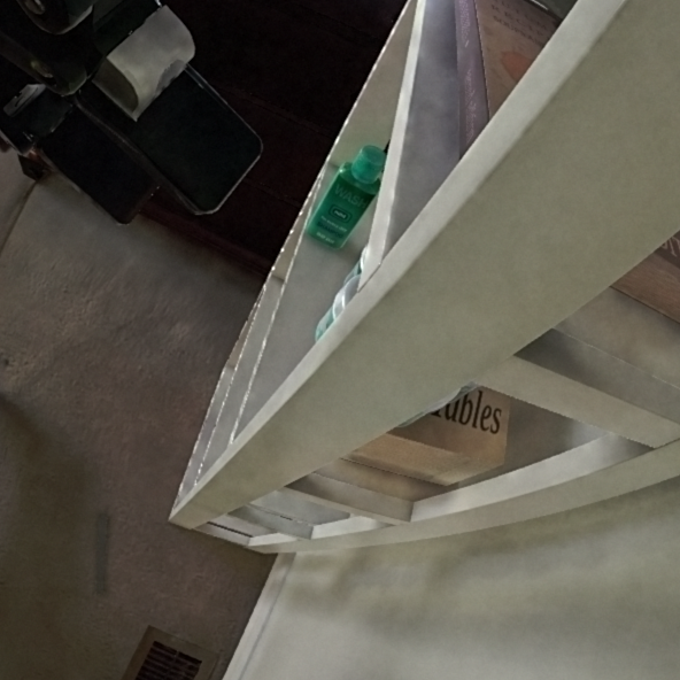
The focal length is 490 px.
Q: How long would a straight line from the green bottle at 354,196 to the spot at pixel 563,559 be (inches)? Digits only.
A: 11.6
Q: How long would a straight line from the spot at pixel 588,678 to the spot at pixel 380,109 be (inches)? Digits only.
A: 17.4
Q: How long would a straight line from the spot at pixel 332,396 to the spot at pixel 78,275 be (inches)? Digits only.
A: 38.0
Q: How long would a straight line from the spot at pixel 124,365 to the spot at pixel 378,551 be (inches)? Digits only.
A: 25.3
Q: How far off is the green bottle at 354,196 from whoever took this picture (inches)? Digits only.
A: 14.6
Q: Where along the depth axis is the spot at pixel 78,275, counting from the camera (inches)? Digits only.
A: 37.5
